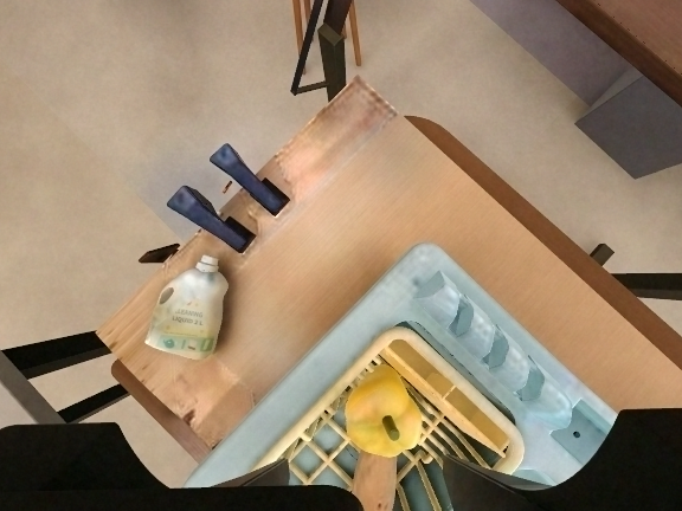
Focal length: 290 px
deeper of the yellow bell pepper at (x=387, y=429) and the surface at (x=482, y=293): surface at (x=482, y=293)
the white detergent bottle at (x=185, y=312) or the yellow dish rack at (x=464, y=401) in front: yellow dish rack
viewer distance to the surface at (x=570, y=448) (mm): 228
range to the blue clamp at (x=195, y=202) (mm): 262
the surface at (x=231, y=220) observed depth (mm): 296
